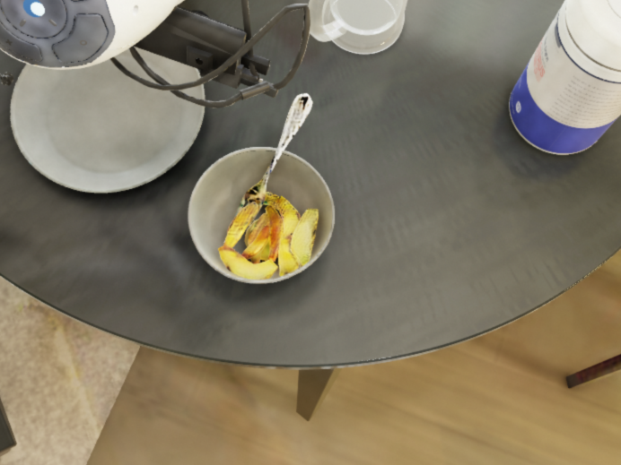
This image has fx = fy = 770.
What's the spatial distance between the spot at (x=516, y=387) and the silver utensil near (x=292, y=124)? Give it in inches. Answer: 38.2
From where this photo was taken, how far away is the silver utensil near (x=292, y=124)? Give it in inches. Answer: 28.9
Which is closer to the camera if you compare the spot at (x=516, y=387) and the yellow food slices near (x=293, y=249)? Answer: yellow food slices near (x=293, y=249)
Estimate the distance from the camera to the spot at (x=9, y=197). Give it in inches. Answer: 31.1
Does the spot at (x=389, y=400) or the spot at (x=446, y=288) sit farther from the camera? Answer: spot at (x=389, y=400)
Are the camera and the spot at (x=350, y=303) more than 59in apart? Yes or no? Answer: No.
